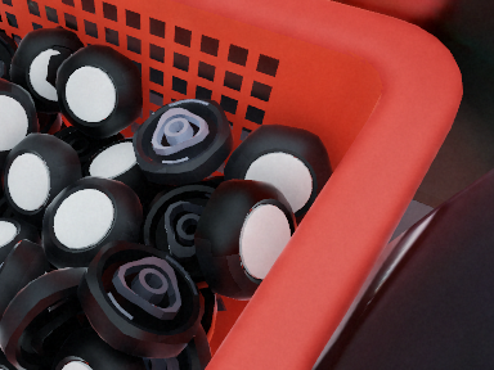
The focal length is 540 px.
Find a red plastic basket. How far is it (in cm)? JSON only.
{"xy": [393, 104], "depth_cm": 11.4}
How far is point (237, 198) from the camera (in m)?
0.127
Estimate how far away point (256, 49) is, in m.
0.146
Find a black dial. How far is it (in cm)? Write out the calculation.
Pixel: (134, 323)
Edges: (91, 261), (190, 340)
Size in the image = sqrt((190 - 91)^2 + (340 - 261)^2) = 127 px
Actual size ≈ 2.9 cm
Depth = focal length * actual size / size in the image = 540 * 2.9 / 127 = 12.3 cm
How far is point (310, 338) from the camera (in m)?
0.087
